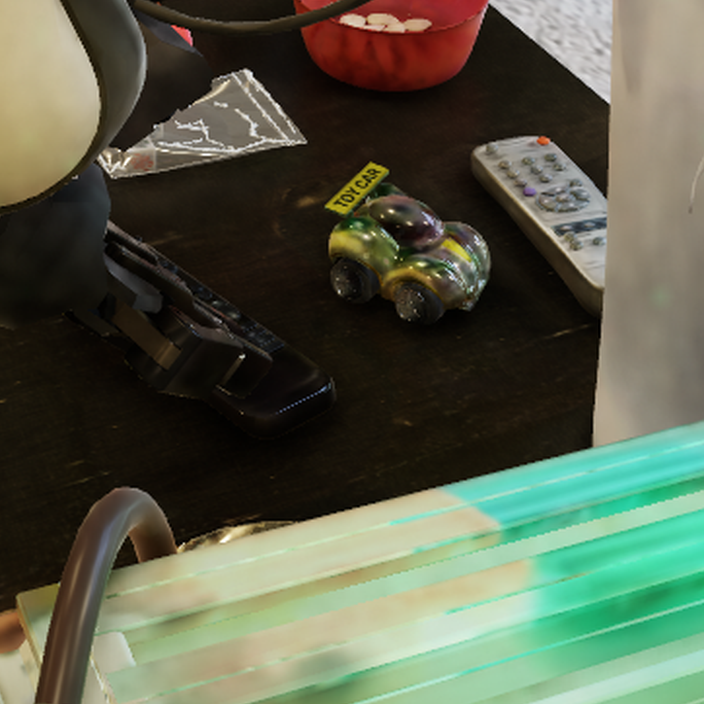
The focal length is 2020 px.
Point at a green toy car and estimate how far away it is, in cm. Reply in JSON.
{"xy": [454, 273], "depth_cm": 98.6}
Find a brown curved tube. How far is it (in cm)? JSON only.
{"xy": [57, 677], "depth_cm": 31.6}
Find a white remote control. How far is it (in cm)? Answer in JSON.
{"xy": [547, 187], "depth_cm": 107.0}
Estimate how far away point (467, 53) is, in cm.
119.5
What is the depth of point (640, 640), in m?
0.363
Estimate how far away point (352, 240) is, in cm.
99.1
